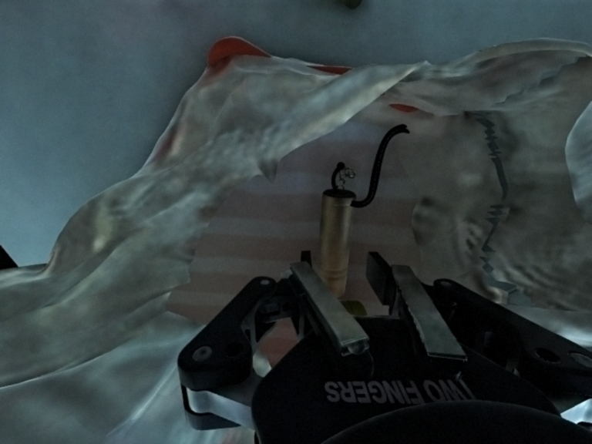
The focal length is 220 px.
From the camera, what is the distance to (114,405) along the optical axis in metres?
0.081

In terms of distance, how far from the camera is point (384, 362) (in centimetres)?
7.2

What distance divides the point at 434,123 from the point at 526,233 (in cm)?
10.4

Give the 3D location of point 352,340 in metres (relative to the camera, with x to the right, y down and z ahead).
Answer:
(0.017, 0.035, 0.065)

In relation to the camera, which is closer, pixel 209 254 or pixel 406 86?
pixel 406 86

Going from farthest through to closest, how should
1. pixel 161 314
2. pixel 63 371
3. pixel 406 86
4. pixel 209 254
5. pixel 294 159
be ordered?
pixel 209 254
pixel 294 159
pixel 406 86
pixel 161 314
pixel 63 371

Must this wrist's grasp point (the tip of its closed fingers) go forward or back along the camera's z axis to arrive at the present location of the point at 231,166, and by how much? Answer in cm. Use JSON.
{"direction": "back", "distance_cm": 3.2}

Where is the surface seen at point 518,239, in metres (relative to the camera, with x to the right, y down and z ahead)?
(0.164, 0.013, 0.163)

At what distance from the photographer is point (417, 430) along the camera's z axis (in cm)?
3.2

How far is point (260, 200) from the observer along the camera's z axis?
186 mm

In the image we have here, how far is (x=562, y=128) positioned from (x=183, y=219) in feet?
0.748

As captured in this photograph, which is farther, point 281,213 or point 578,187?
point 281,213

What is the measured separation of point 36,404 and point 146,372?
0.029 m

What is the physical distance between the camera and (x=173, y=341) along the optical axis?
9.4 cm

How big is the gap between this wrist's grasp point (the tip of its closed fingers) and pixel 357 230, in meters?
0.041

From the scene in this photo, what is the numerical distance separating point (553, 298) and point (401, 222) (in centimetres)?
10.5

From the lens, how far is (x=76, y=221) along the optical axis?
0.419ft

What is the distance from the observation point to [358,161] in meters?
0.171

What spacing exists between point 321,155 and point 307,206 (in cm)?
4.3

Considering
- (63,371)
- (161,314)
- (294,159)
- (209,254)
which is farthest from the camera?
(209,254)

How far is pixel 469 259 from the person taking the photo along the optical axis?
0.633 feet

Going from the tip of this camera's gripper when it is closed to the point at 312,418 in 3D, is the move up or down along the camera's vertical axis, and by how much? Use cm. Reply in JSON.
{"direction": "down", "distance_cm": 1.9}

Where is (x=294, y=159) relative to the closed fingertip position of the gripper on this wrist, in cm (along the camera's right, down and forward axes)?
(-3.3, -7.9, 0.4)

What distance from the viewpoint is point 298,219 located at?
19.1 centimetres

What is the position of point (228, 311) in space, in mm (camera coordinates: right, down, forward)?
(-28, 37, 92)

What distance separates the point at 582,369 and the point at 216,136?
0.168 m

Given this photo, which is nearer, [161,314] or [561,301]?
[161,314]
